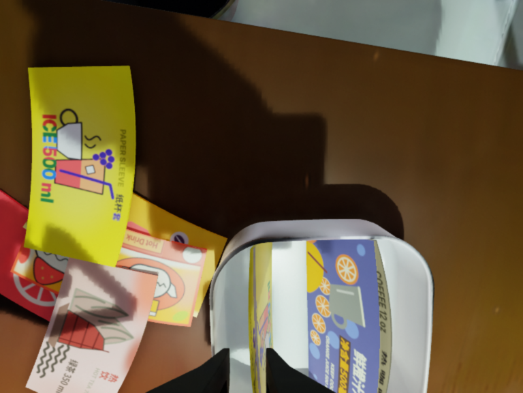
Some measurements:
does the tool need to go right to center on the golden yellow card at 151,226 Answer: No.
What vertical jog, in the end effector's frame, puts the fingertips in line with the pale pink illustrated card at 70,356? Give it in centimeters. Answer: down 5.1
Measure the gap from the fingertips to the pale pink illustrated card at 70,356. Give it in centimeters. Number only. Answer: 15.5
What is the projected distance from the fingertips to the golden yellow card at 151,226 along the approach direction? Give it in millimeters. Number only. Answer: 87
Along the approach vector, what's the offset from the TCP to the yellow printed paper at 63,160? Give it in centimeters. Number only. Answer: 8.1
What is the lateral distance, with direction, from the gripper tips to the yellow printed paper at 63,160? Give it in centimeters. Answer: left 11.2
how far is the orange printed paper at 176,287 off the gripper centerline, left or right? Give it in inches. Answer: left 1.9
